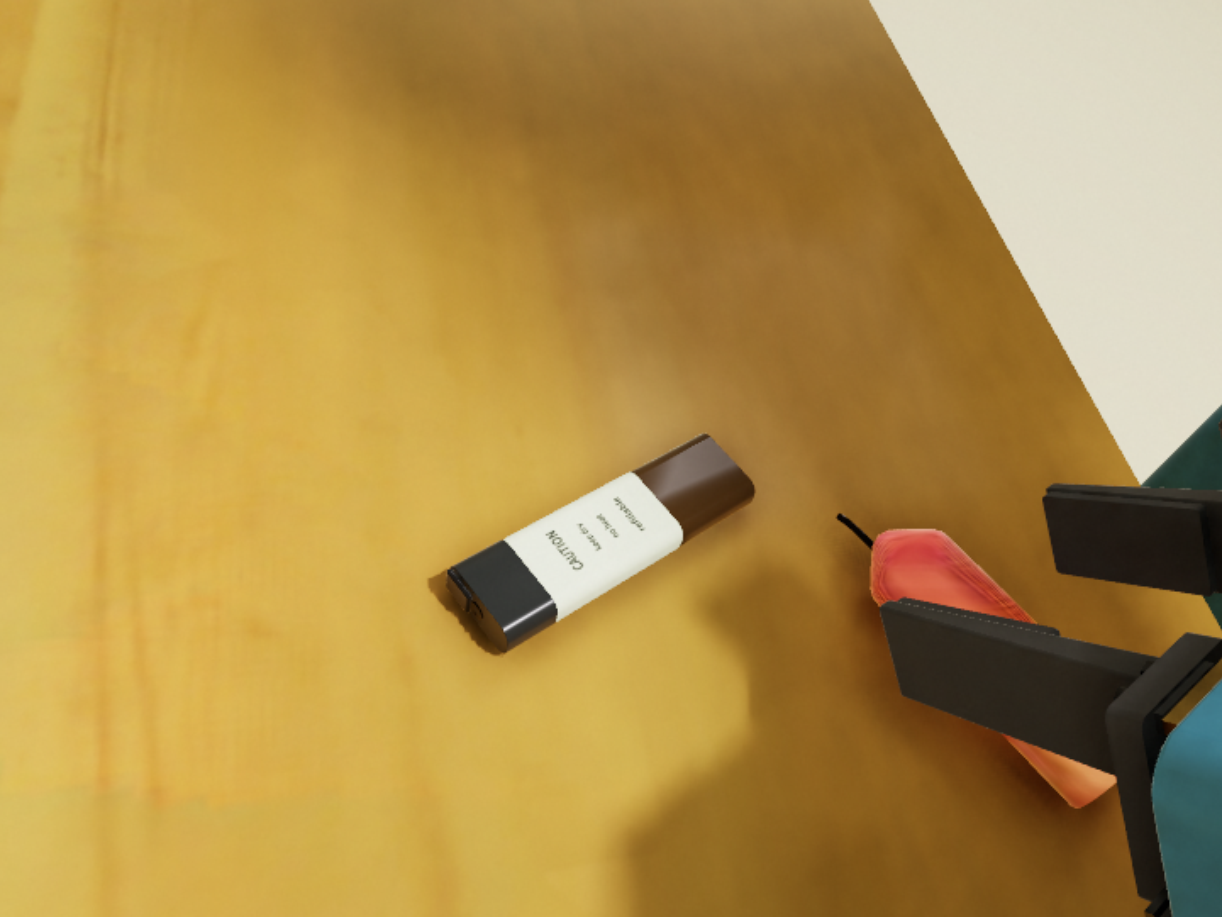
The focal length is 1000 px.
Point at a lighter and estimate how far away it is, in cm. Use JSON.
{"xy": [700, 472], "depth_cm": 27.1}
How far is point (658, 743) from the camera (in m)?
0.24
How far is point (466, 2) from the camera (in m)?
0.39
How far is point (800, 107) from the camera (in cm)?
40.8
